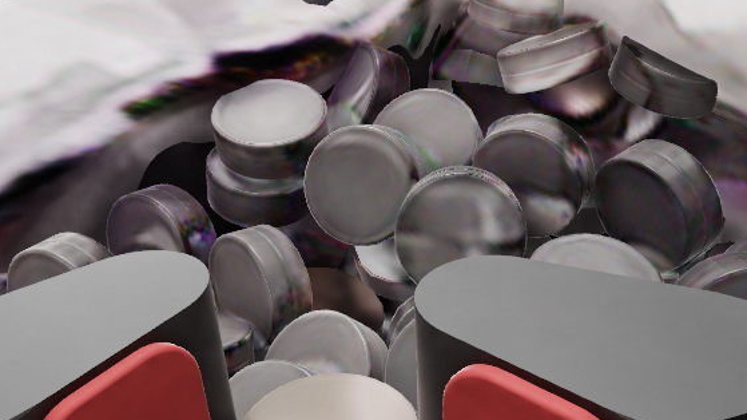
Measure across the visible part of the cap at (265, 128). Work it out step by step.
Physical span: about 3.2 cm
Endpoints: (213, 133), (328, 124)
Span in pixels = sqrt((328 - 213)^2 + (133 - 124)^2) = 115 px
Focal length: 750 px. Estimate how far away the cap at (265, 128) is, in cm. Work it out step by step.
Distance from the camera = focal length * physical span / span in pixels = 750 * 3.2 / 115 = 20.9 cm
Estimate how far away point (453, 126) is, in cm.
21.8
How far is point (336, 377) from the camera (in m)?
0.15
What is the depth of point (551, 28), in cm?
24.0
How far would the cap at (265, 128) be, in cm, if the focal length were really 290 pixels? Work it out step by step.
Distance from the camera = focal length * physical span / span in pixels = 290 * 3.2 / 115 = 8.1 cm
